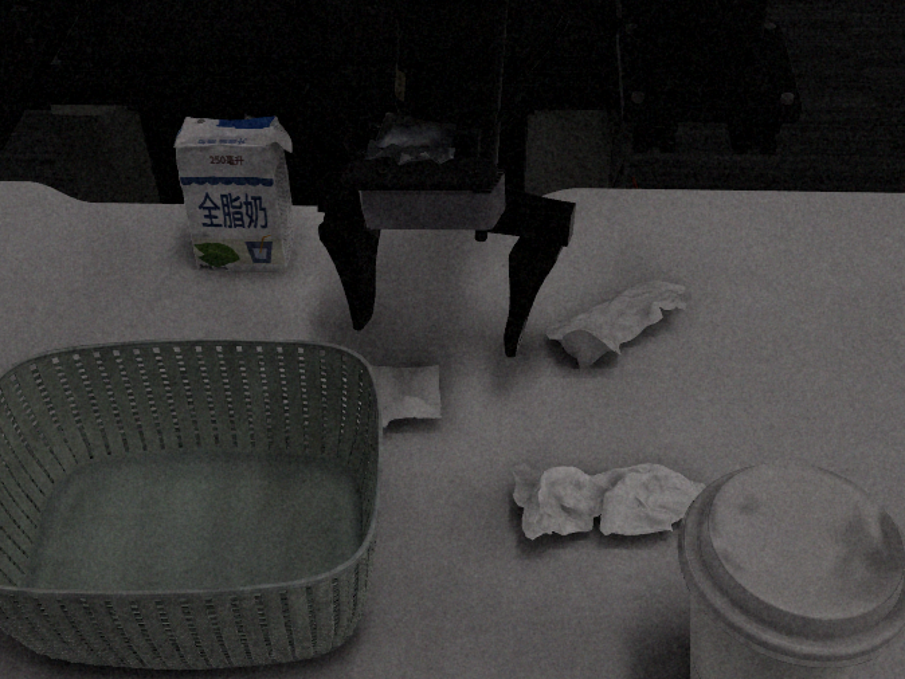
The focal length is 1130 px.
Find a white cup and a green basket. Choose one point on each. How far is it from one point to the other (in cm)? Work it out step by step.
White cup: pixel (772, 595), depth ≈ 43.5 cm
Green basket: pixel (155, 545), depth ≈ 63.0 cm
Gap in the image plane ≈ 26.6 cm
Depth gap = 63.0 - 43.5 = 19.5 cm
Distance = √(gap in the image plane² + depth gap²) = √(26.6² + 19.5²) = 33.0 cm
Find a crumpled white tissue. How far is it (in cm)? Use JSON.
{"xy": [625, 326], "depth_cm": 70.0}
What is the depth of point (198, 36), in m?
1.029
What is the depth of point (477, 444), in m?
0.662
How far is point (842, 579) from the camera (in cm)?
43.9
